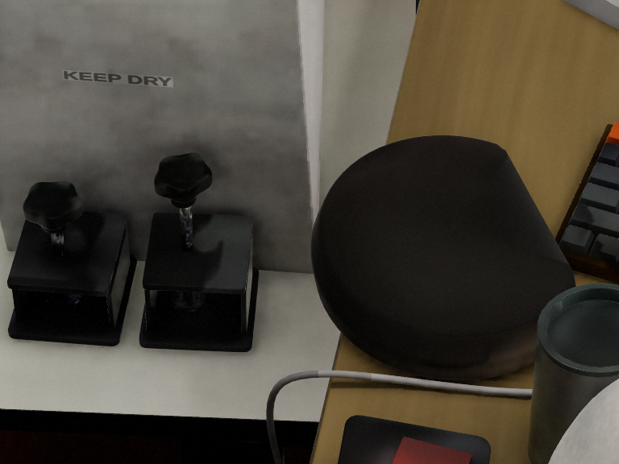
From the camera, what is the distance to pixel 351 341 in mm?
1388

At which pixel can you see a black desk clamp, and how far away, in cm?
(185, 265), 151.7 cm

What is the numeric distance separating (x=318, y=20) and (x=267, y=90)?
282 mm

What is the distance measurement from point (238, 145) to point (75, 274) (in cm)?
16.2

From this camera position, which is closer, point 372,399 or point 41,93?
point 372,399

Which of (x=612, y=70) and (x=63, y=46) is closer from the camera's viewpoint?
(x=63, y=46)

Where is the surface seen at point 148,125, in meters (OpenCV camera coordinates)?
(-0.122, -0.081, 1.495)

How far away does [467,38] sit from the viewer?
1636 mm

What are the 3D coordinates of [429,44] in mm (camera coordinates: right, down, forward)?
(99, -155, 1629)

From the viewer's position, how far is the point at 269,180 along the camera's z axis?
1529mm

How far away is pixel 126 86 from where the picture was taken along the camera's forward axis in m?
1.466

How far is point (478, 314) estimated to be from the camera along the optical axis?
135.8 centimetres

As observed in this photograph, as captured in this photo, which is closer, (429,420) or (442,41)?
(429,420)

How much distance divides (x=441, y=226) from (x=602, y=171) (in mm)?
154

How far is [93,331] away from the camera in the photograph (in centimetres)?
155.4

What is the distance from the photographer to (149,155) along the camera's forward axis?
152.1 centimetres

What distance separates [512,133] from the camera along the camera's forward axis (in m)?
1.552

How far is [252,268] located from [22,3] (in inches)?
12.46
